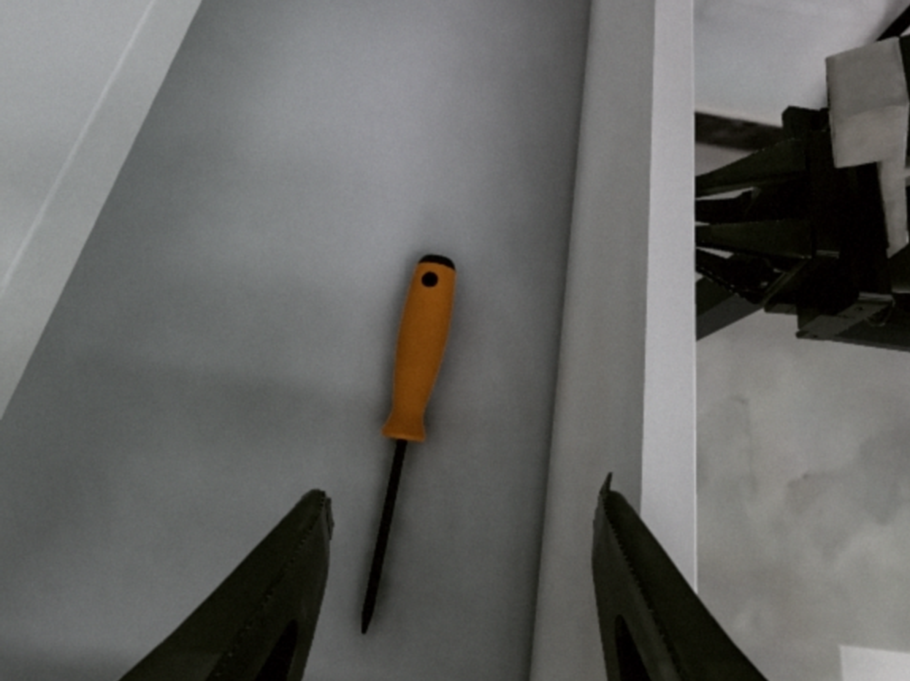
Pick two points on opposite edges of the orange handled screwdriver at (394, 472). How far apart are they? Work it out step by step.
True size: about 17.6 cm
Edge pixels: (363, 634), (438, 255)
Size in the image = sqrt((438 - 363)^2 + (634 - 255)^2) = 386 px
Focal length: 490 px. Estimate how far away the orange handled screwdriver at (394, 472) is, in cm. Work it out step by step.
Depth = focal length * true size / size in the image = 490 * 17.6 / 386 = 22.3 cm
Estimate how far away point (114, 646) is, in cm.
21.1
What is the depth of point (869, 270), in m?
0.21
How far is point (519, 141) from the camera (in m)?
0.32
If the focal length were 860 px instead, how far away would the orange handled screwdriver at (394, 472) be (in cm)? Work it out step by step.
Depth = focal length * true size / size in the image = 860 * 17.6 / 386 = 39.2 cm
